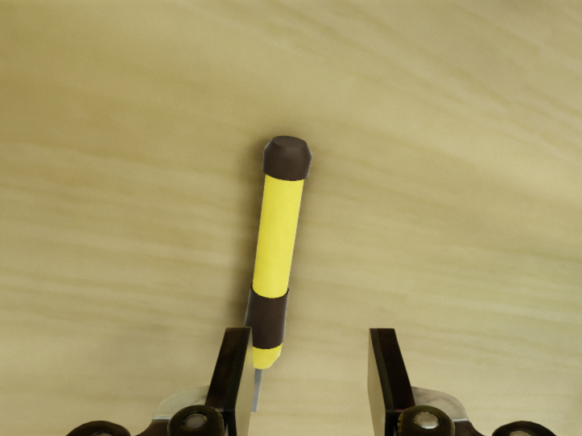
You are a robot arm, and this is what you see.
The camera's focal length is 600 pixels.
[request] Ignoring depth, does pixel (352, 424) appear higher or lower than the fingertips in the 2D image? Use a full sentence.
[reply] In the 2D image, pixel (352, 424) appears lower than the fingertips.
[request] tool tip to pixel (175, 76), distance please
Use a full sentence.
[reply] Measured from the fingertips, pixel (175, 76) is 3.4 inches away.
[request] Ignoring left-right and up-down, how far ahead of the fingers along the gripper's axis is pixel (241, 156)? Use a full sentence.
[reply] Depth-wise, along the approach, pixel (241, 156) lies in front of the fingers by 0.8 inches.
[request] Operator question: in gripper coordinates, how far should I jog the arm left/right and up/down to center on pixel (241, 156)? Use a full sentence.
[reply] In the gripper's own frame, pointing the fingers straight at pixel (241, 156) calls for a shift of 0.8 inches left and 2.1 inches up.
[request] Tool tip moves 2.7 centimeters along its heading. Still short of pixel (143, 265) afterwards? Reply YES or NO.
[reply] NO
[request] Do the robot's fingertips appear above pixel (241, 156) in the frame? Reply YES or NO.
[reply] NO.
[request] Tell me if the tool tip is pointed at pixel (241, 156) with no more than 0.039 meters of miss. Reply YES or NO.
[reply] NO
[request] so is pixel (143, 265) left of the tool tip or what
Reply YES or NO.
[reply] YES
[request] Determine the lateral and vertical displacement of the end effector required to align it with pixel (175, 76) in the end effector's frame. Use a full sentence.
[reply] The in-plane displacement from the gripper axis to pixel (175, 76) amounts to 1.4 inches left and 3.1 inches up.
